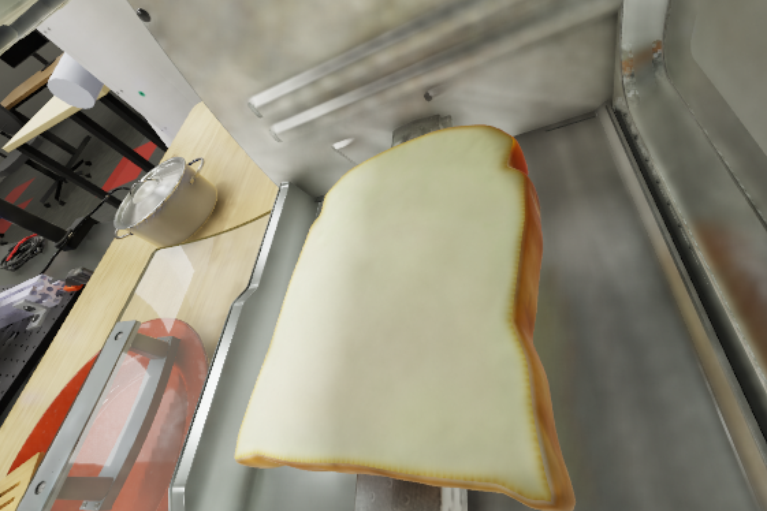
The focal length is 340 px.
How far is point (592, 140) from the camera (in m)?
0.178
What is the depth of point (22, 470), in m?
0.296
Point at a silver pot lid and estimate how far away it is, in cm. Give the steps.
Location: (140, 196)
Edges: (113, 224), (185, 162)
Span in the image = sqrt((185 - 113)^2 + (224 - 162)^2) = 95 px
Real span: about 12.3 cm
Depth = focal length * real span / span in the image = 340 * 12.3 / 95 = 44.0 cm
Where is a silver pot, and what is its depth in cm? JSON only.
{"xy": [174, 215], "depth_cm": 42.7}
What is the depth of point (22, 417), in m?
0.412
